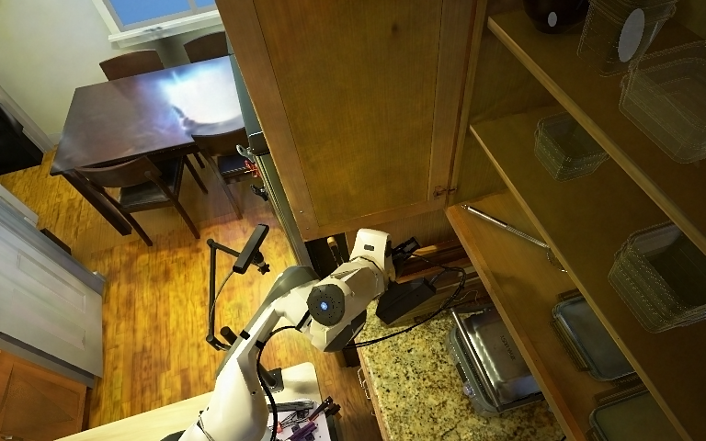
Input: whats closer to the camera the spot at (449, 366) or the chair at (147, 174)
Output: spot at (449, 366)
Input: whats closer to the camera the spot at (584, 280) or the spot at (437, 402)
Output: spot at (584, 280)
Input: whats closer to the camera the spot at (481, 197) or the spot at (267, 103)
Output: spot at (267, 103)
